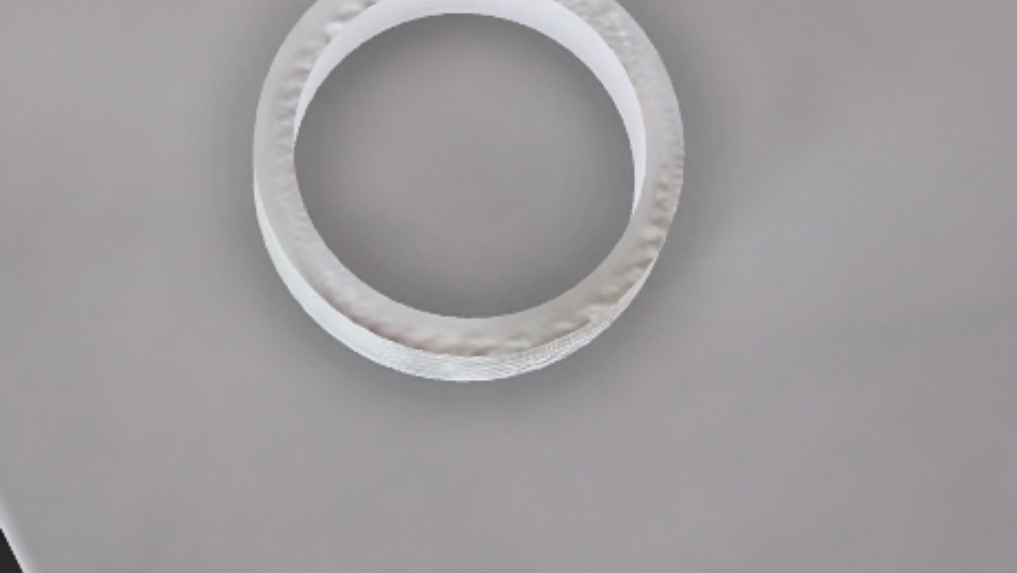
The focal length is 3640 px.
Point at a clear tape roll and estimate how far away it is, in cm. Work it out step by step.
Position in the image: (290, 246)
Endpoints: (254, 161), (683, 161)
Apparent size = 683 - 254 = 429 px
True size ≈ 4.5 cm
Depth = focal length × true size / apparent size = 3640 × 4.5 / 429 = 38.2 cm
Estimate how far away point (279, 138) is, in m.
0.379
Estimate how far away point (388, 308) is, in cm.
37.5
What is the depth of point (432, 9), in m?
0.395
